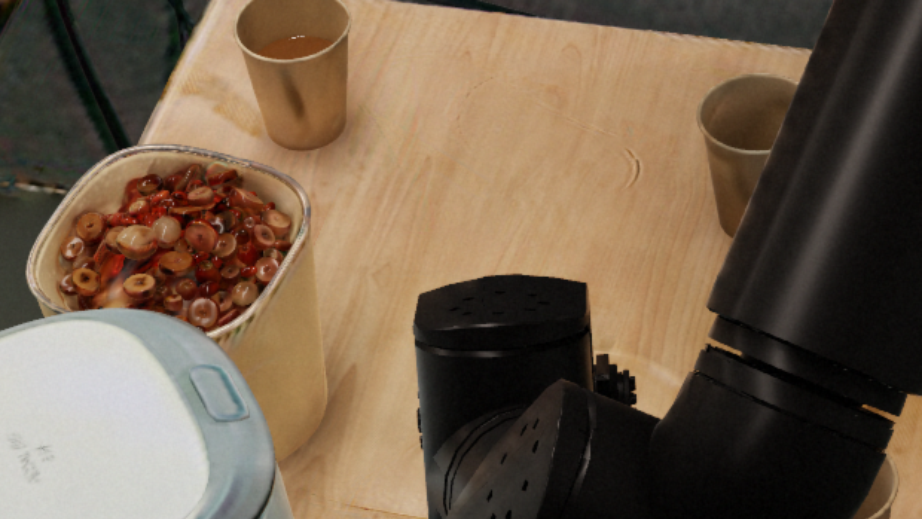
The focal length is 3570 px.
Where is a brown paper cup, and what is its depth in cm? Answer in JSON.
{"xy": [298, 78], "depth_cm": 215.6}
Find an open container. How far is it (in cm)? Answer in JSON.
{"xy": [110, 200], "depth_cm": 203.0}
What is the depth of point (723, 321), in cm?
126.9
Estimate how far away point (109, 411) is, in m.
1.719
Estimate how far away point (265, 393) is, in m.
1.986
